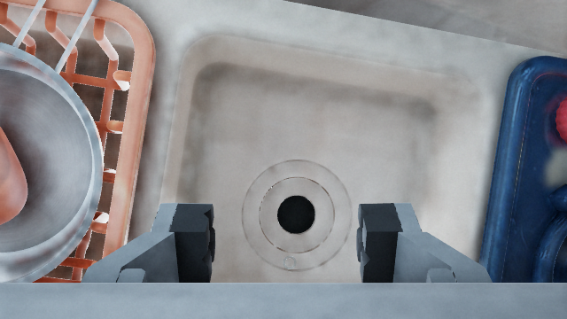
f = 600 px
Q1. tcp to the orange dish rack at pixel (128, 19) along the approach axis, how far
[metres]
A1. 0.081 metres

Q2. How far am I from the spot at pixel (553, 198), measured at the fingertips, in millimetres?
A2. 134 millimetres

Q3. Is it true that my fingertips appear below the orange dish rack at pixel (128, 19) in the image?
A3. yes

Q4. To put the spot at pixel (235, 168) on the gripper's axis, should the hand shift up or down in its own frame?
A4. down

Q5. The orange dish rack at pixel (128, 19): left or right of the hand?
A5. left

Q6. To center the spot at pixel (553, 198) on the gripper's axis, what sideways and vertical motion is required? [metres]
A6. 0.112 metres right and 0.032 metres down

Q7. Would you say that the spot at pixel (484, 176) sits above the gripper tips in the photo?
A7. yes

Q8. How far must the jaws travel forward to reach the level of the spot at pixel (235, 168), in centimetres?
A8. 11.6 centimetres

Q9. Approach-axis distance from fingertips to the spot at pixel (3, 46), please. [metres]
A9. 0.069 metres

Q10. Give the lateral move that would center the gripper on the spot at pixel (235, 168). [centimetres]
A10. 2.5 centimetres left

